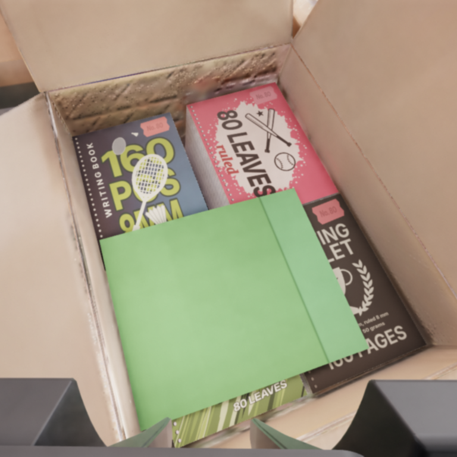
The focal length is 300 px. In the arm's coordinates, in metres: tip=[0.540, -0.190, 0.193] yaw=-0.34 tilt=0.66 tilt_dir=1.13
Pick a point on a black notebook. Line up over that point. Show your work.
Black notebook: at (396, 329)
Going straight down, the gripper lands at: (192, 376)
Error right in the picture: about 0.232 m
Error up in the picture: about 0.047 m
Picture right, in the arm's axes = (cos(yaw), sin(yaw)) = (cos(-0.34), sin(-0.34)) = (0.943, -0.333)
Picture up, in the arm's axes = (-sin(yaw), cos(yaw)) = (0.333, 0.943)
Move = error right * picture right + error up * picture up = 0.232 * (0.943, -0.333) + 0.047 * (0.333, 0.943) = (0.234, -0.033) m
Target = tip + move = (0.540, -0.190) + (0.234, -0.033) = (0.774, -0.223) m
Length of the move = sqrt(0.234^2 + (-0.033)^2) = 0.236 m
Lined up already (within 0.02 m)? 0.236 >= 0.02, so no
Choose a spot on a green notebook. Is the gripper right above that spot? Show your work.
Green notebook: at (256, 400)
Going straight down, the gripper lands at: (192, 376)
Error right in the picture: about 0.067 m
Error up in the picture: about -0.023 m
Picture right, in the arm's axes = (cos(yaw), sin(yaw)) = (cos(-0.34), sin(-0.34)) = (0.943, -0.333)
Picture up, in the arm's axes = (-sin(yaw), cos(yaw)) = (0.333, 0.943)
Move = error right * picture right + error up * picture up = 0.067 * (0.943, -0.333) + (-0.023) * (0.333, 0.943) = (0.056, -0.044) m
Target = tip + move = (0.540, -0.190) + (0.056, -0.044) = (0.596, -0.234) m
Length of the move = sqrt(0.056^2 + (-0.044)^2) = 0.071 m
Lined up (within 0.02 m)? 0.071 >= 0.02, so no
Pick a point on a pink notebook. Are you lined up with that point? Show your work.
Pink notebook: at (273, 153)
Going straight down, the gripper lands at: (192, 376)
Error right in the picture: about 0.113 m
Error up in the picture: about 0.280 m
Picture right, in the arm's axes = (cos(yaw), sin(yaw)) = (cos(-0.34), sin(-0.34)) = (0.943, -0.333)
Picture up, in the arm's axes = (-sin(yaw), cos(yaw)) = (0.333, 0.943)
Move = error right * picture right + error up * picture up = 0.113 * (0.943, -0.333) + 0.280 * (0.333, 0.943) = (0.200, 0.226) m
Target = tip + move = (0.540, -0.190) + (0.200, 0.226) = (0.740, 0.036) m
Length of the move = sqrt(0.200^2 + 0.226^2) = 0.302 m
Lined up (within 0.02 m)? 0.302 >= 0.02, so no
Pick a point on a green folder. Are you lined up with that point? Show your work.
Green folder: at (246, 301)
Going straight down, the gripper lands at: (192, 376)
Error right in the picture: about 0.061 m
Error up in the picture: about 0.077 m
Picture right, in the arm's axes = (cos(yaw), sin(yaw)) = (cos(-0.34), sin(-0.34)) = (0.943, -0.333)
Picture up, in the arm's axes = (-sin(yaw), cos(yaw)) = (0.333, 0.943)
Move = error right * picture right + error up * picture up = 0.061 * (0.943, -0.333) + 0.077 * (0.333, 0.943) = (0.083, 0.052) m
Target = tip + move = (0.540, -0.190) + (0.083, 0.052) = (0.623, -0.138) m
Length of the move = sqrt(0.083^2 + 0.052^2) = 0.098 m
Lined up (within 0.02 m)? 0.098 >= 0.02, so no
